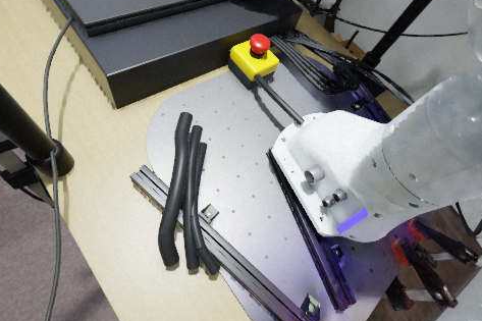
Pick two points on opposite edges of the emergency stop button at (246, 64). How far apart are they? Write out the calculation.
True size ≈ 8.7 cm
Endpoints: (232, 72), (271, 52)
Size in pixels = √((271 - 232)² + (72 - 52)²) = 44 px
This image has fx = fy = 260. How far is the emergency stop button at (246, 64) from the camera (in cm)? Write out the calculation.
Distance from the camera = focal length × true size / size in pixels = 260 × 8.7 / 44 = 51.4 cm
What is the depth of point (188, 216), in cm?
34.1
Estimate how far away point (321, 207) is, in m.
0.382
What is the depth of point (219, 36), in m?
0.467
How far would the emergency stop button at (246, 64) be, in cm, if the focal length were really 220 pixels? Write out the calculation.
Distance from the camera = focal length × true size / size in pixels = 220 × 8.7 / 44 = 43.5 cm
